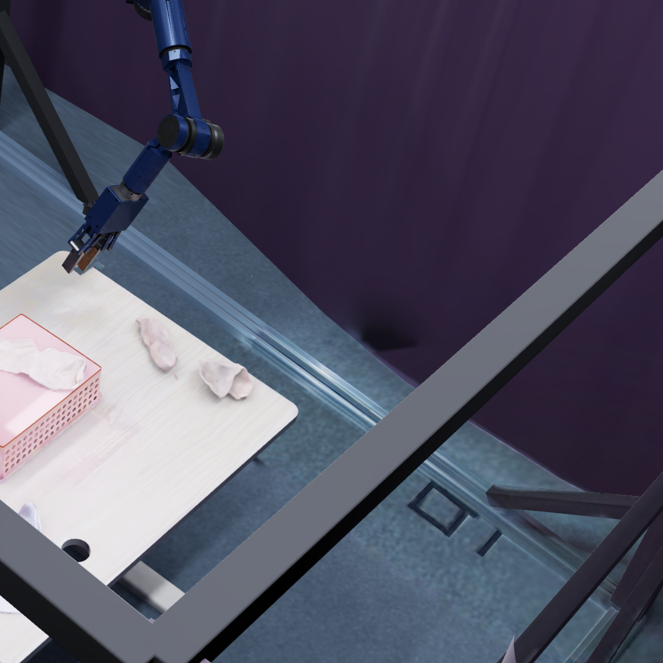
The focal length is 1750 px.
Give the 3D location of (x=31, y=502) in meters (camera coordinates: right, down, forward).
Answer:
(-0.505, 0.287, 2.947)

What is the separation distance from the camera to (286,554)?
131.5 centimetres

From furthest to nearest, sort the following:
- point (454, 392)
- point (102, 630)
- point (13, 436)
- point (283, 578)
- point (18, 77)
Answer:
point (18, 77) → point (13, 436) → point (454, 392) → point (283, 578) → point (102, 630)

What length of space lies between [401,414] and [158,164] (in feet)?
5.449

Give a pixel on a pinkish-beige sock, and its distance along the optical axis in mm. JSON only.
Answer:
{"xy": [229, 376], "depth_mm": 3246}

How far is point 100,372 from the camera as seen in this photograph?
3146 millimetres

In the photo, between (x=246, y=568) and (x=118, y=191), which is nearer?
(x=246, y=568)

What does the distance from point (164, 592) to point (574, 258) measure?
7.198 feet

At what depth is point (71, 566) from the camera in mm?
1265

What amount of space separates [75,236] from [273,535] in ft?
6.107

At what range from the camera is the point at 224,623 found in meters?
1.258

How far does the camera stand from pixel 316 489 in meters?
1.367

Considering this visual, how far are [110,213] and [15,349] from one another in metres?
0.303

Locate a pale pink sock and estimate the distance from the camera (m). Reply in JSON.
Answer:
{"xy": [44, 363], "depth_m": 3.100}

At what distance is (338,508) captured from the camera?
1.358m

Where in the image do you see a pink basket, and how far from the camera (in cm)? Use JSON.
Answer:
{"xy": [2, 404], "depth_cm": 303.2}

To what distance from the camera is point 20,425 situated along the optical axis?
3008 millimetres

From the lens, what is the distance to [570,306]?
1.591m

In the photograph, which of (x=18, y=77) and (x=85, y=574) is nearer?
(x=85, y=574)

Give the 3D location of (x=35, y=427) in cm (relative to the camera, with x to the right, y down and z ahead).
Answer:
(-51.3, 16.7, 302.9)
